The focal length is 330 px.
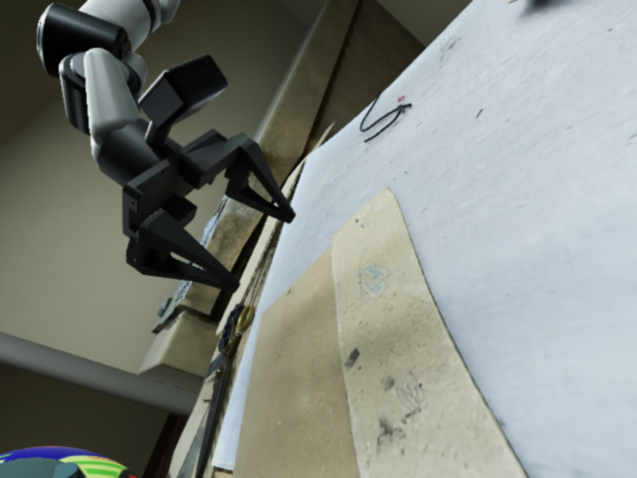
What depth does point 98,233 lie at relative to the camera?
1253 millimetres

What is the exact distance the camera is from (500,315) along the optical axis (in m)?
0.20

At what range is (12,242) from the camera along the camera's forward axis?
1.10 m

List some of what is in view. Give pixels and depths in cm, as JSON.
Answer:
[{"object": "black looped cord", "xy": [404, 106], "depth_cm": 45.9}, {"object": "brass handled scissors", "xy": [233, 341], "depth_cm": 53.5}]

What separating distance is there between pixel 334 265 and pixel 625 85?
278 millimetres

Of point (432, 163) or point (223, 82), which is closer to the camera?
point (223, 82)

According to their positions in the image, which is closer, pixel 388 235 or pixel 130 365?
pixel 388 235

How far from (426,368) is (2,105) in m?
1.72

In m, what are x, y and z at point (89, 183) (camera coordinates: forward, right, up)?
(1.300, -0.897, 0.216)

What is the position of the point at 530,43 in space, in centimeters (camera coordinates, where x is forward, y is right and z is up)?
(29.8, 19.0, 17.5)

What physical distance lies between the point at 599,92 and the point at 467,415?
0.22 m

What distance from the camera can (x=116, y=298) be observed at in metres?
1.21

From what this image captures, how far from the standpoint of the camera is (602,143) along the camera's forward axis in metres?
0.20

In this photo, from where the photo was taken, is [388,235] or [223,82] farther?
[388,235]

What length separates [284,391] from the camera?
1.126ft

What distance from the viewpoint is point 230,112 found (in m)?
1.83

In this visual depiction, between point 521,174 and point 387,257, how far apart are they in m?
0.13

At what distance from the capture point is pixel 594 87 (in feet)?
0.72
